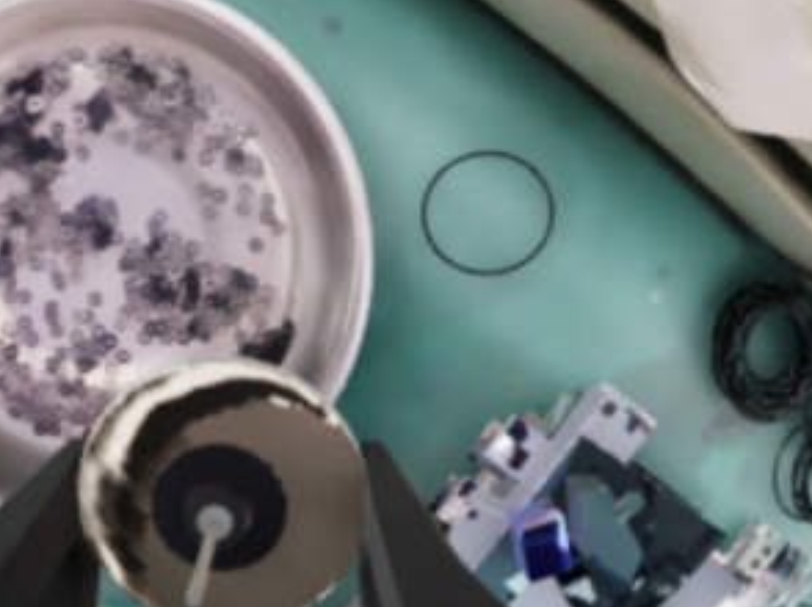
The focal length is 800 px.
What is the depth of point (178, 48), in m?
0.181
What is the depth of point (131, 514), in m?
0.105
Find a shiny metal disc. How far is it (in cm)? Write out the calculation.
Pixel: (178, 475)
Endpoints: (80, 493), (363, 493)
Apparent size = 363 - 80 = 283 px
True size ≈ 3.8 cm
Distance = focal length × true size / apparent size = 800 × 3.8 / 283 = 10.7 cm
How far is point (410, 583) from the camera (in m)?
0.076
